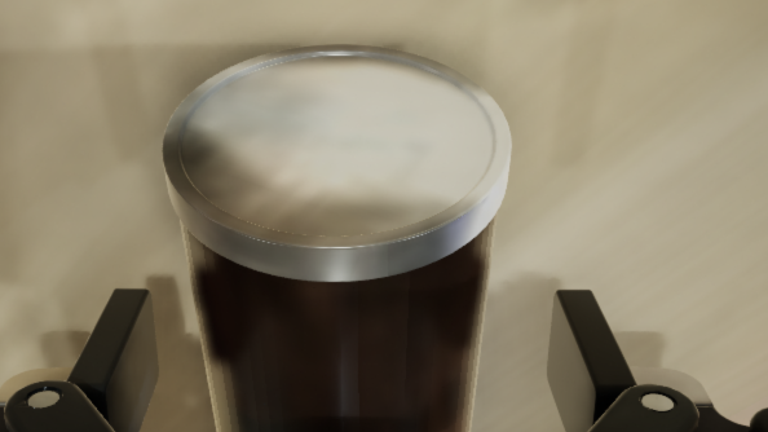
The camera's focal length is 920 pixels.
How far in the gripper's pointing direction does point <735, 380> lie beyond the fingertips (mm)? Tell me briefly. Roughly 26 millimetres ahead of the tips.
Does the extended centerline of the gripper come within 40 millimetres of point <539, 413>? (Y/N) N
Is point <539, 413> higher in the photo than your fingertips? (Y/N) N.
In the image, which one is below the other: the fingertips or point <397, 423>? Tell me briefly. Point <397, 423> appears below the fingertips in the image.
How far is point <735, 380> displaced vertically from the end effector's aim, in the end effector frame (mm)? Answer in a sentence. Nudge it 34 millimetres down.
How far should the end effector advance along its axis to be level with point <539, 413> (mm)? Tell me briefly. 30 millimetres from the fingertips.
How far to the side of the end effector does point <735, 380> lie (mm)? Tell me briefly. Roughly 97 millimetres to the right for point <735, 380>.
